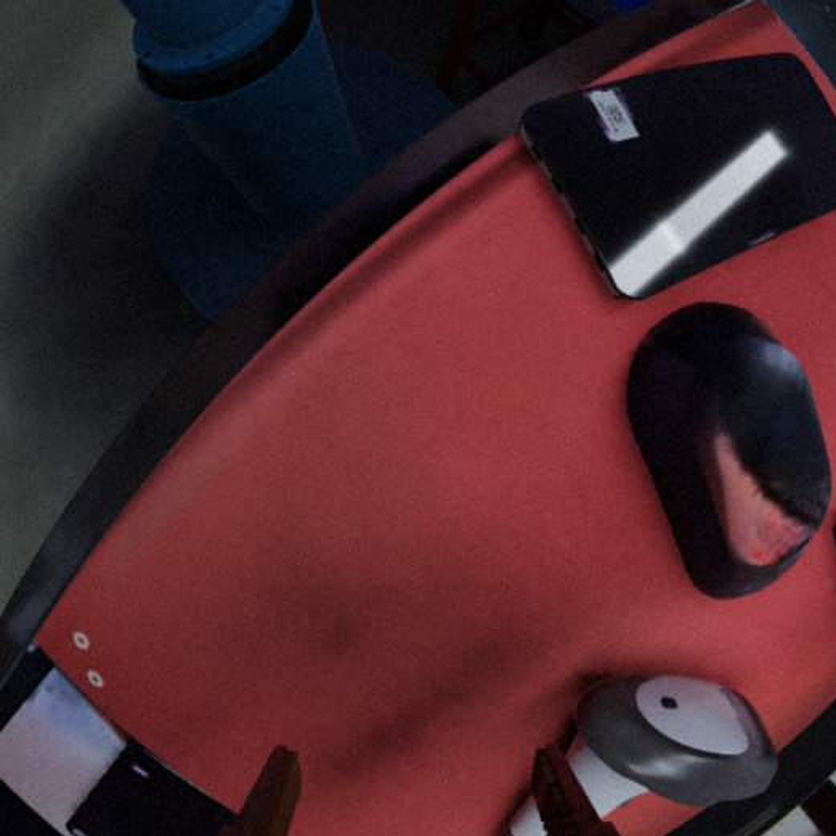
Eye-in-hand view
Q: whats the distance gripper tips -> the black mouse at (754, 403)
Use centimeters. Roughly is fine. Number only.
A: 15
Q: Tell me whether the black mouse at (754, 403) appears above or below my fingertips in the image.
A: above
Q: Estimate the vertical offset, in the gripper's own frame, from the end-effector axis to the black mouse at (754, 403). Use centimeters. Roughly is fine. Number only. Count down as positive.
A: -11
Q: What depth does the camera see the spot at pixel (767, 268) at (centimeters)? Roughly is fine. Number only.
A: 15
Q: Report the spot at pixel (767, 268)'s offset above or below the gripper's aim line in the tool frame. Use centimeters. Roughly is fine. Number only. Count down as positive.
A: -17
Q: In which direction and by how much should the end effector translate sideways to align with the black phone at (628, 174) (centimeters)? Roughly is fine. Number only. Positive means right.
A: 7
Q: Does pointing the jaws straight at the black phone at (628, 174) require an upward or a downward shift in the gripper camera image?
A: up
